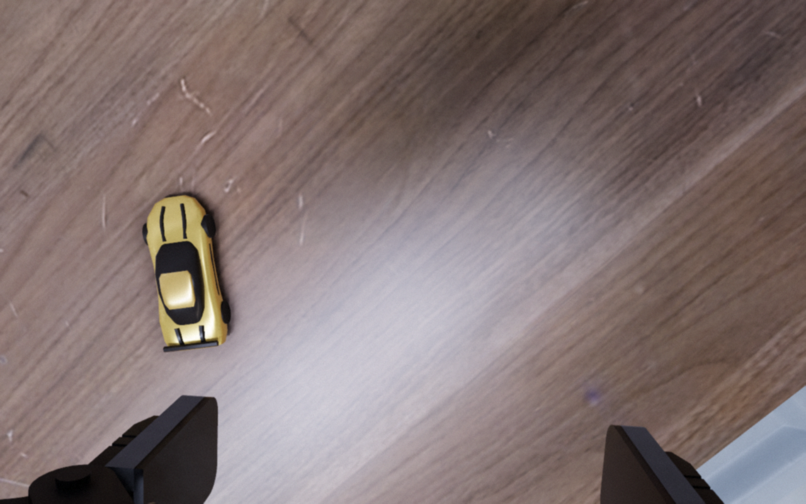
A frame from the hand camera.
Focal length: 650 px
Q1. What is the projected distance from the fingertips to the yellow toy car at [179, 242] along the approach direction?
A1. 0.153 m

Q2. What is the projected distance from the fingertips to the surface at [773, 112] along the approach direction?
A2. 0.160 m

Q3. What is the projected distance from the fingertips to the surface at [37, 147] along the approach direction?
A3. 0.167 m

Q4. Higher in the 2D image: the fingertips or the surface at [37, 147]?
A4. The surface at [37, 147]

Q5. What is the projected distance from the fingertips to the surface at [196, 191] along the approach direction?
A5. 0.166 m

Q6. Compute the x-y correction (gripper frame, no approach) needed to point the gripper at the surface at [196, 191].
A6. 0.108 m to the left; 0.050 m up

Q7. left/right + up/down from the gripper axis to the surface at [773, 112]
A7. 0.155 m to the right; 0.085 m up

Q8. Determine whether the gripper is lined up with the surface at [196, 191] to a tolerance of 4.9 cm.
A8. Nope

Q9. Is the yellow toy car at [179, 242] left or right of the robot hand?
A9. Left

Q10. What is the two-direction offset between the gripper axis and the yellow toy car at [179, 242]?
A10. 0.113 m to the left; 0.026 m up

